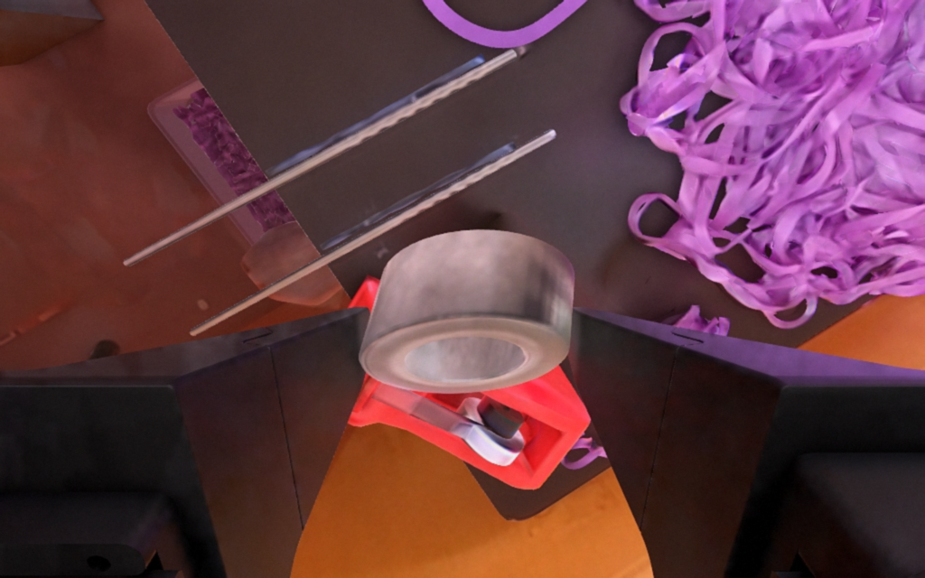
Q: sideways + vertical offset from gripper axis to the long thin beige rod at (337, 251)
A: It's 7.1 cm left and 3.4 cm down.
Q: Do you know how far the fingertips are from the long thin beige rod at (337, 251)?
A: I'd put it at 16.6 cm.
